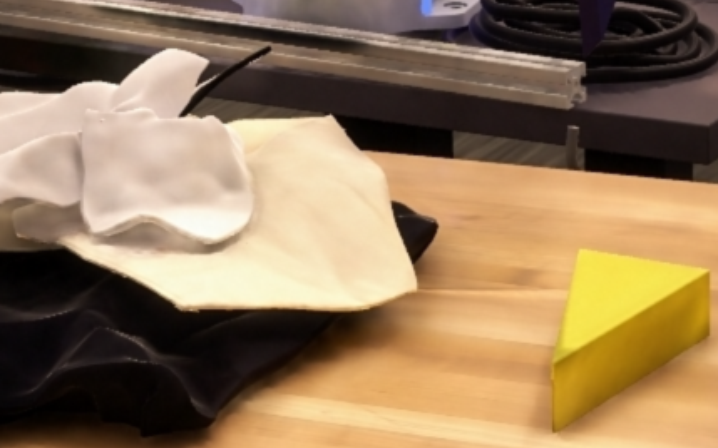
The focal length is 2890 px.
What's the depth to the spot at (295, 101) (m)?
Approx. 1.9 m.
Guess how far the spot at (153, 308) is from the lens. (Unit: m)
Approx. 1.4 m.
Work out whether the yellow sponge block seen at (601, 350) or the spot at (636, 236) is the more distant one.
The spot at (636, 236).
